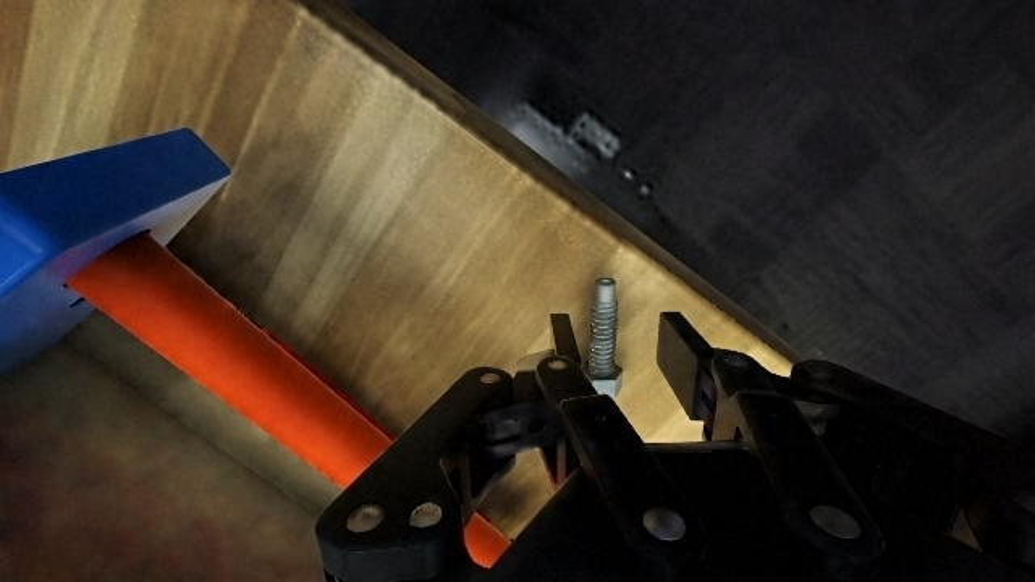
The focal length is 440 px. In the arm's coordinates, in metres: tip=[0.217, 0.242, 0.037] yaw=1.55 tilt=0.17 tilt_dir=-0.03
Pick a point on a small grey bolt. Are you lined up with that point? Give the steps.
Small grey bolt: pixel (600, 311)
Where the gripper would land: (606, 317)
Offset right in the image: about -0.002 m
Offset up in the image: about 0.003 m
Image right, in the arm's axes = (cos(yaw), sin(yaw)) = (cos(1.55), sin(1.55)) = (0.021, 1.000)
Image up, in the arm's axes = (-sin(yaw), cos(yaw)) = (-1.000, 0.021)
Move = offset right * image right + offset up * image up = -0.002 * (0.021, 1.000) + 0.003 * (-1.000, 0.021) = (-0.003, -0.002) m
Target = tip + move = (0.217, 0.242) + (-0.003, -0.002) = (0.214, 0.240) m
Distance to move = sqrt((-0.003)^2 + (-0.002)^2) = 0.004 m
Lined up (within 0.02 m)? 0.004 < 0.02, so yes
